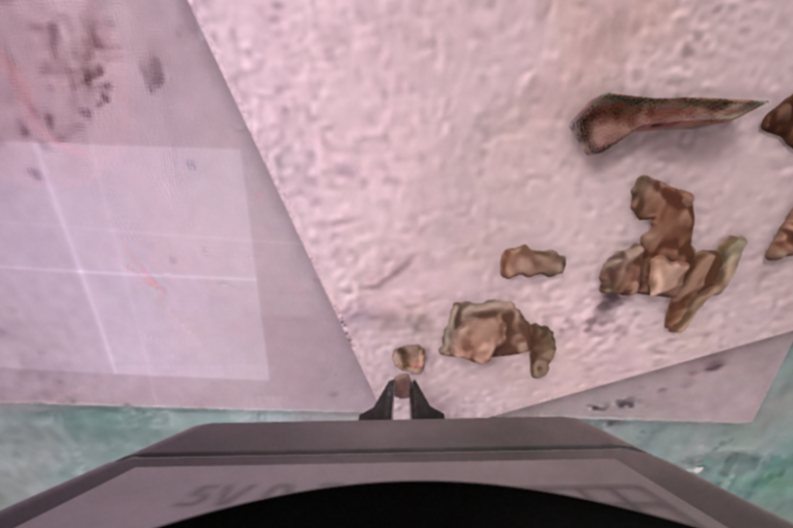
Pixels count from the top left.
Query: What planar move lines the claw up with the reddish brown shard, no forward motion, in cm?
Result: Right by 10 cm; up by 12 cm
